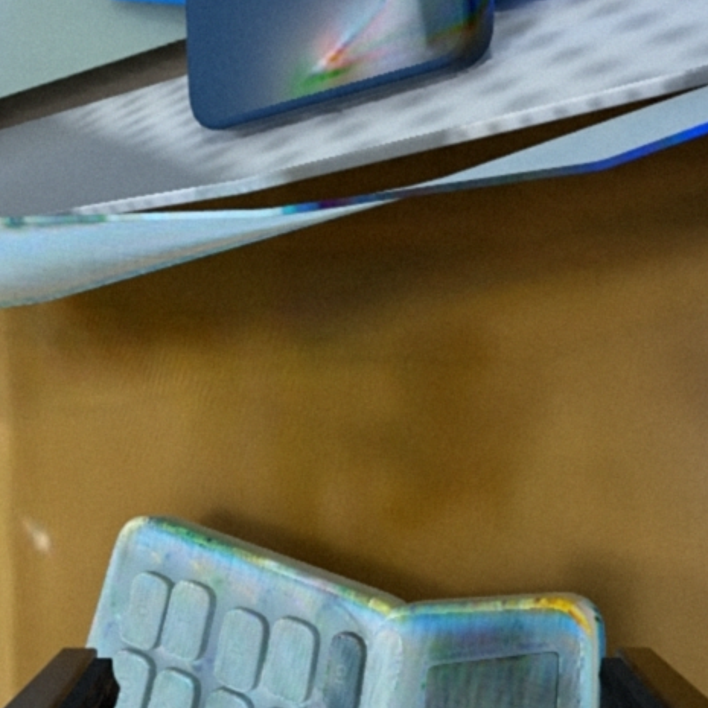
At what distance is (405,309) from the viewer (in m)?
0.238

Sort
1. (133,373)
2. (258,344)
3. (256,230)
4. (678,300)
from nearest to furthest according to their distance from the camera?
1. (256,230)
2. (678,300)
3. (258,344)
4. (133,373)

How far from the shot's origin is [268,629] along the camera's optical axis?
0.737 feet

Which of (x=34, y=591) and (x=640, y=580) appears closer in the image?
(x=640, y=580)

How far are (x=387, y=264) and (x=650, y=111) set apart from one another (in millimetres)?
95

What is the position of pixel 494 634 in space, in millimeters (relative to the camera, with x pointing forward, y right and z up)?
(200, 24, -49)

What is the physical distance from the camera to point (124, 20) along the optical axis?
0.269 metres

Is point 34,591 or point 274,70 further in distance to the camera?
point 34,591

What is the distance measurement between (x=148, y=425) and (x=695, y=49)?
0.546 feet

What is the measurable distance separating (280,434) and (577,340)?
2.89 inches

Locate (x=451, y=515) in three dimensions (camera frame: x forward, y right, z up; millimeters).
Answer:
(230, 19, -32)

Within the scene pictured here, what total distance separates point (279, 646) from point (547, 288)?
8.6cm

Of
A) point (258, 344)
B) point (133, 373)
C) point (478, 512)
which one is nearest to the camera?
point (478, 512)

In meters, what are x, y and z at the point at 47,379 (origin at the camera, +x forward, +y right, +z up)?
(0.300, -0.081, -0.007)

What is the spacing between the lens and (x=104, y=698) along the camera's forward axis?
4.78 inches

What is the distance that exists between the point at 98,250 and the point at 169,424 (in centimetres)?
8.2

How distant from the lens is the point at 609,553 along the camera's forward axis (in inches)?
8.31

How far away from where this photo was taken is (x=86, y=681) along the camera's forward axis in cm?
12.0

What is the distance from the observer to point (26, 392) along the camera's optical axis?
1.000ft

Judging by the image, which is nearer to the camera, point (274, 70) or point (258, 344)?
point (274, 70)

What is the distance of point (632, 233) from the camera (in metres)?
0.211

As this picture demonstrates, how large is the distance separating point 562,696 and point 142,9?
0.177 metres

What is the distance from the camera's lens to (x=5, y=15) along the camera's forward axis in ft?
0.946
